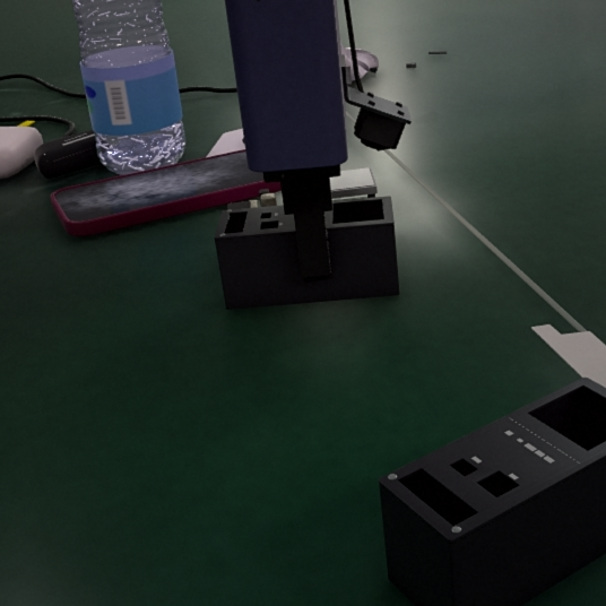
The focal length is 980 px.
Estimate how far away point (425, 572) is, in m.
0.316
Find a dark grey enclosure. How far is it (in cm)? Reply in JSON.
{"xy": [440, 530], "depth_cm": 29.9}
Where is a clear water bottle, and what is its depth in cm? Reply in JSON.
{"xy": [113, 63], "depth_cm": 71.1}
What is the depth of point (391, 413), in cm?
43.7
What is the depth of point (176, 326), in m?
0.528
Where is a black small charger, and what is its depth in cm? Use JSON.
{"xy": [62, 154], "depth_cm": 75.7}
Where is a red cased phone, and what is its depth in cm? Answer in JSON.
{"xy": [181, 179], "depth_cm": 71.0}
